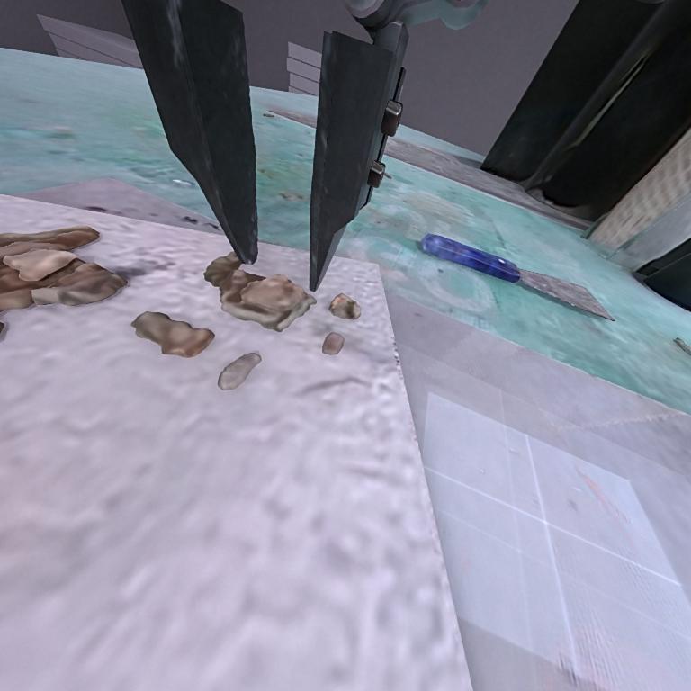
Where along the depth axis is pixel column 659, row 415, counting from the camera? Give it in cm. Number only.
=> 13.5
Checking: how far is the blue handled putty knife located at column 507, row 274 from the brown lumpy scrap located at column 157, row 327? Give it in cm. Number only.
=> 28.9
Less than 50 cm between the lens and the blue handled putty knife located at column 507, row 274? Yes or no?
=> Yes.
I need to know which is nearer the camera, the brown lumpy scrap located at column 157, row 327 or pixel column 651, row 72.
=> brown lumpy scrap located at column 157, row 327
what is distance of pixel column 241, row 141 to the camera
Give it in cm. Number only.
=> 6.0
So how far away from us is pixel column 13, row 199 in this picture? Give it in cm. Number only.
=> 11.3
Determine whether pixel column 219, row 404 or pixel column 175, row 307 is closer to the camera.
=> pixel column 219, row 404
